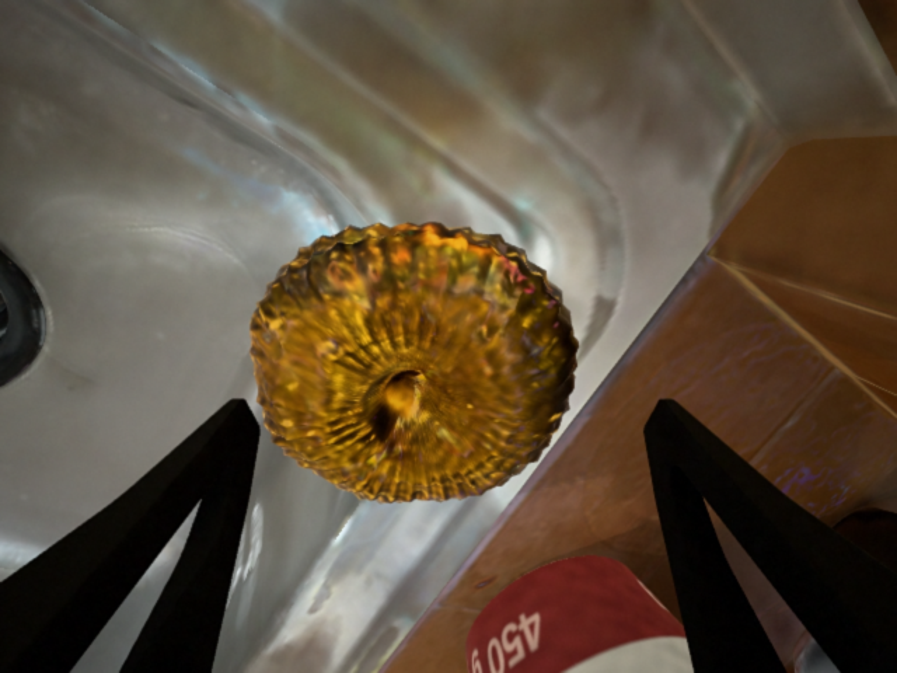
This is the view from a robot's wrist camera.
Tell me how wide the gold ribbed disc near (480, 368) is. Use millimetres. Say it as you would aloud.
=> Eighty millimetres
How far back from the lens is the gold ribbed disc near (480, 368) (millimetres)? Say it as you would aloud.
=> One hundred seven millimetres
